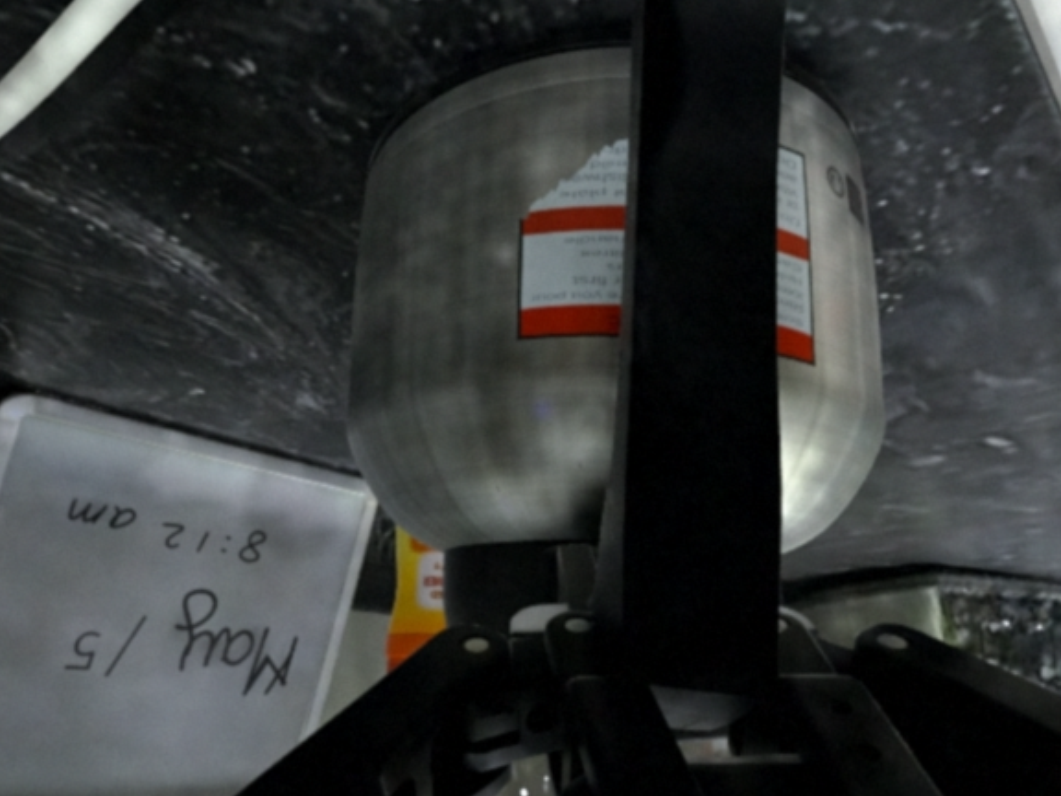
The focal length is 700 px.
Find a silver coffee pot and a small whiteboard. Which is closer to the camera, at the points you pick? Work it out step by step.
Silver coffee pot: at (693, 358), depth: about 11.1 cm
Small whiteboard: at (78, 697), depth: about 48.1 cm
Depths: 11.1 < 48.1
Closer to the camera: silver coffee pot
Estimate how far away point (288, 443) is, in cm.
52.9
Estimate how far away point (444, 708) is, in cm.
10.5
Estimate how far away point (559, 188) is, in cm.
16.0
